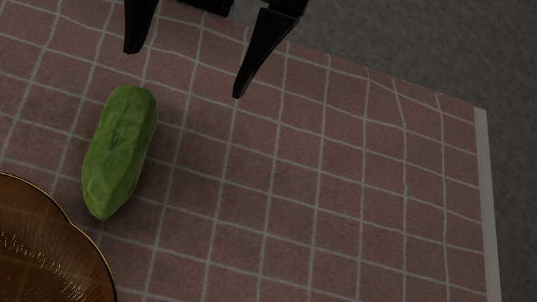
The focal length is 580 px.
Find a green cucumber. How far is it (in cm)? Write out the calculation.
Pixel: (114, 146)
Edges: (89, 143), (144, 161)
Apparent size = √((144 - 89)² + (161 - 143)²) = 58 px
Actual size ≈ 4.8 cm
Distance from the camera = focal length · actual size / apparent size = 580 · 4.8 / 58 = 48.0 cm
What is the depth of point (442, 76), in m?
1.758
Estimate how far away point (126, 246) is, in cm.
47.9
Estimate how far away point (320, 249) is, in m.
0.530
